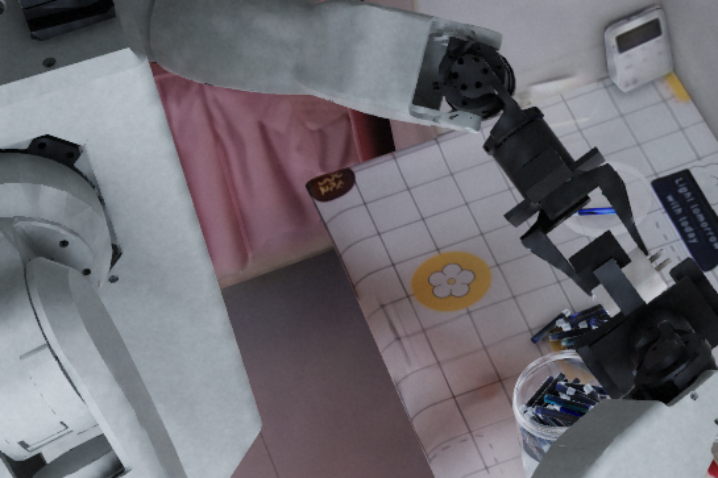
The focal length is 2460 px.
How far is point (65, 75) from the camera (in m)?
1.685
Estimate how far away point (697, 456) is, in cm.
189.5
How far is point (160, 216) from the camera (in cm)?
179.9
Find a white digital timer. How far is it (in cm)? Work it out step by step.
Location: (631, 55)
Endpoints: (607, 56), (669, 44)
Apparent span = √((669 - 607)² + (56 - 44)²) = 63 px
Physical span ≈ 7.1 cm
Depth = focal length × physical span / apparent span = 2460 × 7.1 / 63 = 277.2 cm
